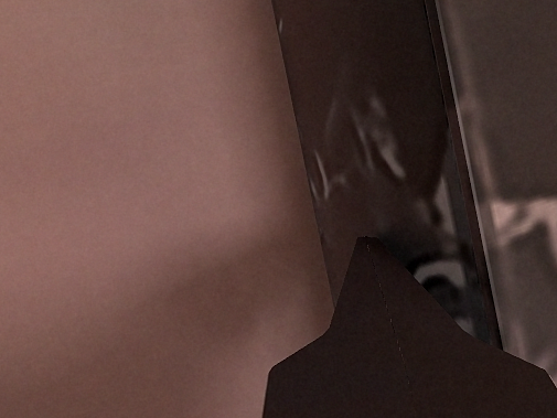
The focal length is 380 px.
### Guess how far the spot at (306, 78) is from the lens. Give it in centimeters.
8.0 cm.

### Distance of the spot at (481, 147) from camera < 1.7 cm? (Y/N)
N.

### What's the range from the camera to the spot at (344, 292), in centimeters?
Depth: 4.7 cm.

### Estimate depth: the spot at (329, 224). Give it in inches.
3.4 in from the camera.

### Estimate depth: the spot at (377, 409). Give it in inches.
Looks like 1.2 in.

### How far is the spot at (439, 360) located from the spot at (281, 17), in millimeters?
That's roughly 79 mm.

